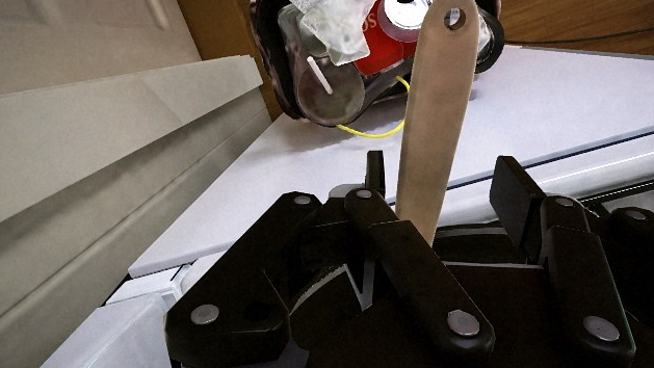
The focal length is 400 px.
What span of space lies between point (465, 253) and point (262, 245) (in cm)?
17.7

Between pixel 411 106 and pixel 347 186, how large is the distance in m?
0.04

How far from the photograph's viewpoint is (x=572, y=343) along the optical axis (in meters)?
0.07

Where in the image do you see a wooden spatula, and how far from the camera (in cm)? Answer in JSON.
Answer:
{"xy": [433, 121], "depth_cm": 15.2}

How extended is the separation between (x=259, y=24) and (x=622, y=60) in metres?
0.50

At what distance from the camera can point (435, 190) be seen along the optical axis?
17.4 cm

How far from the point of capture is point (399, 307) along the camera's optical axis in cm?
8.6

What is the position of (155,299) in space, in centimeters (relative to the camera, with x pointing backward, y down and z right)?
(-30.6, 8.4, -12.5)

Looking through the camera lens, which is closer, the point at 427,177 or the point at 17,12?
the point at 427,177

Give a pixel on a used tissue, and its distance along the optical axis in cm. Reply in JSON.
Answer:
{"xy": [347, 11], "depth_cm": 41.0}

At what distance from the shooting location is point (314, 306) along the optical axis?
0.800 feet

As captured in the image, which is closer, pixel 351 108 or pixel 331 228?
pixel 331 228

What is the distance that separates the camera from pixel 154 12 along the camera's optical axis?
3.103 ft

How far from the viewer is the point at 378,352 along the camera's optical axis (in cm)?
7.6

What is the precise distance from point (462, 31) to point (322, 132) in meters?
0.49

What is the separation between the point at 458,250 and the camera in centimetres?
24.0

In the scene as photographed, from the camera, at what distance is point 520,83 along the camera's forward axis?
0.51 metres

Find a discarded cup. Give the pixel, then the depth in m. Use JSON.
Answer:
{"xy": [330, 106], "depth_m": 0.498}

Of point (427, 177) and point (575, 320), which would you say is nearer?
point (575, 320)

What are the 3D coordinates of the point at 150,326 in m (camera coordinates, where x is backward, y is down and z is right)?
(-0.291, 0.099, -0.122)
